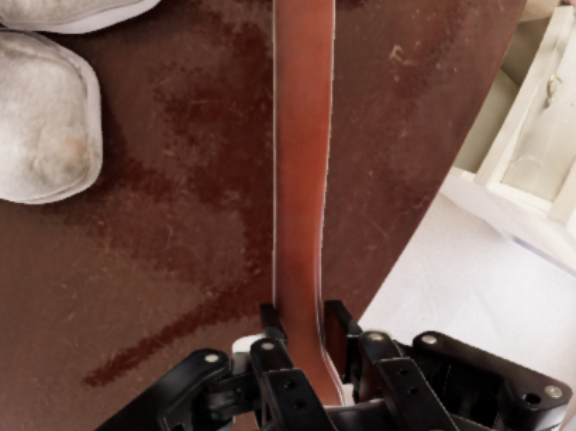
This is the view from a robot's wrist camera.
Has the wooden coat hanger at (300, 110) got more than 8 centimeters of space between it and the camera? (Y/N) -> Y
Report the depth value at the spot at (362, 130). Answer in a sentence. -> From where the picture was taken, the spot at (362, 130) is about 24.7 centimeters away.
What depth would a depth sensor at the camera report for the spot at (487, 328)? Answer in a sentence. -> The spot at (487, 328) appears at a camera distance of 135.4 centimeters.
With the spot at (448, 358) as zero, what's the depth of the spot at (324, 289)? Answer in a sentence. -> The front-to-back separation from the spot at (448, 358) back to the spot at (324, 289) is 16.3 centimeters.
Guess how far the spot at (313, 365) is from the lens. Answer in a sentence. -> Looking through the camera, the spot at (313, 365) is about 16.5 centimeters away.
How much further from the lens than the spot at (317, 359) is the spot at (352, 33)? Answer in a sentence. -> Along the optical axis, the spot at (352, 33) is offset behind the spot at (317, 359) by 6.3 centimeters.
